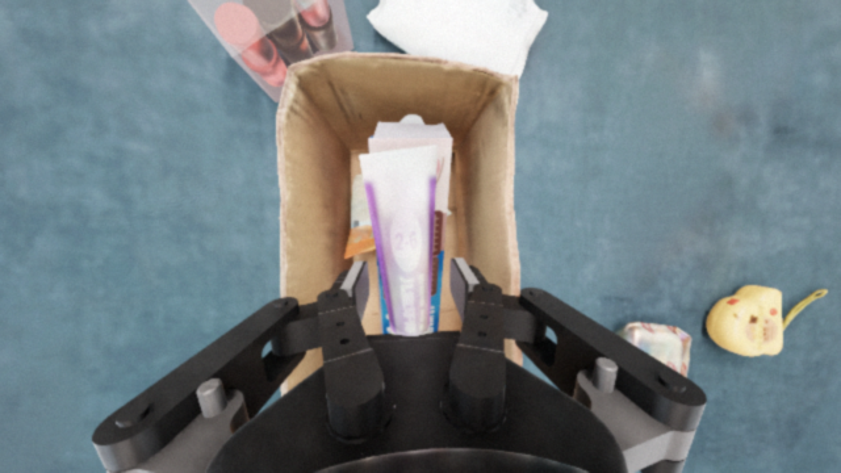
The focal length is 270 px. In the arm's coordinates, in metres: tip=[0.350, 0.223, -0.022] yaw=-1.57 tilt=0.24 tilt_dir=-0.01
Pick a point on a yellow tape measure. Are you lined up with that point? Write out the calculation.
Yellow tape measure: at (737, 333)
Going straight down, the gripper lands at: (409, 268)
Error right in the image ≈ 0.371 m
Error up in the image ≈ -0.100 m
Image right, in the arm's axes = (cos(yaw), sin(yaw)) = (cos(-1.57), sin(-1.57)) = (0.001, -1.000)
Image up, in the arm's axes = (-sin(yaw), cos(yaw)) = (1.000, 0.001)
Move = error right × image right + error up × image up = 0.371 × (0.001, -1.000) + (-0.100) × (1.000, 0.001) = (-0.100, -0.371) m
New position = tip + move = (0.350, 0.223) + (-0.100, -0.371) = (0.250, -0.148) m
Distance to move = √((-0.100)² + (-0.371)²) = 0.384 m
Lined up (within 0.02 m)? 0.384 ≥ 0.02, so no
